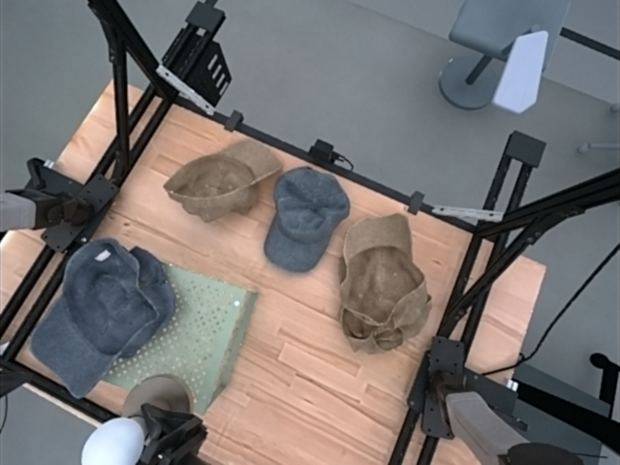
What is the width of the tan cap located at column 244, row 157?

173 mm

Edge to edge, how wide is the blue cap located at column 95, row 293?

183 mm

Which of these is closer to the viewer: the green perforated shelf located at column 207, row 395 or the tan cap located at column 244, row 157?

the green perforated shelf

